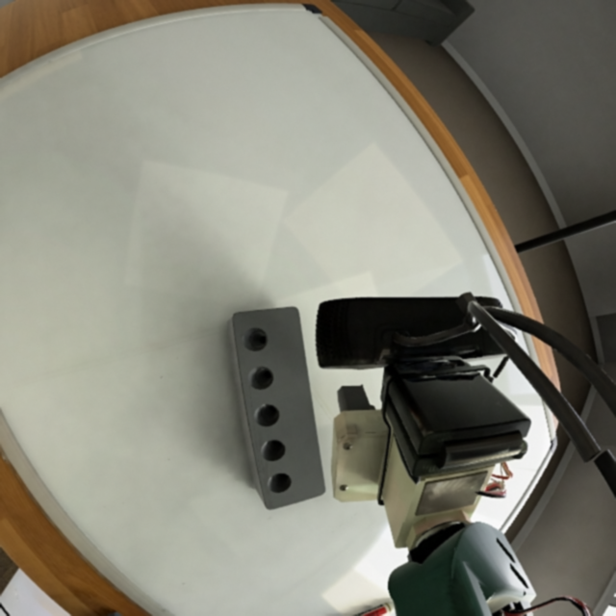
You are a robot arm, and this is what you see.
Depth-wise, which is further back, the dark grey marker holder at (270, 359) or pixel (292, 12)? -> Pixel (292, 12) is the farther one.
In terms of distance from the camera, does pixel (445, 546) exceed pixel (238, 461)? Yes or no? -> No
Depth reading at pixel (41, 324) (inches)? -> Its depth is about 6.8 in.
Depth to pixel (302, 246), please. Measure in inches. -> Somewhere near 10.4 in.
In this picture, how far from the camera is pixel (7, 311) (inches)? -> I'd say 6.3 in.
